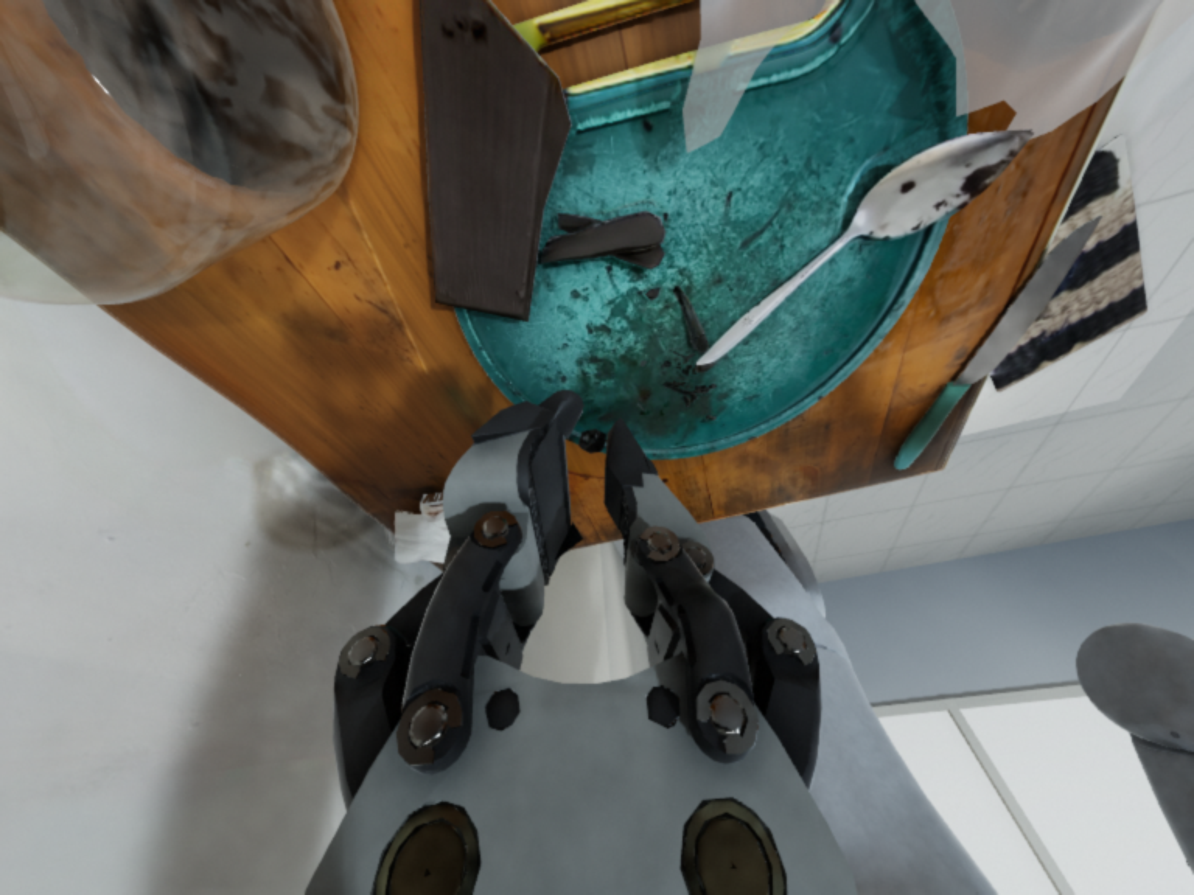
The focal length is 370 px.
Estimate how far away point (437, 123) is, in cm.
16.8
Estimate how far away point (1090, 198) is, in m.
0.905
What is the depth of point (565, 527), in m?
0.126
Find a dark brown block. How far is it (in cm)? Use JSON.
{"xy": [484, 87], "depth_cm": 16.1}
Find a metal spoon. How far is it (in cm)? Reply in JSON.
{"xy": [900, 193], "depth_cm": 20.2}
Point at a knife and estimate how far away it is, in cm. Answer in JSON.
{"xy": [981, 364], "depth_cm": 29.6}
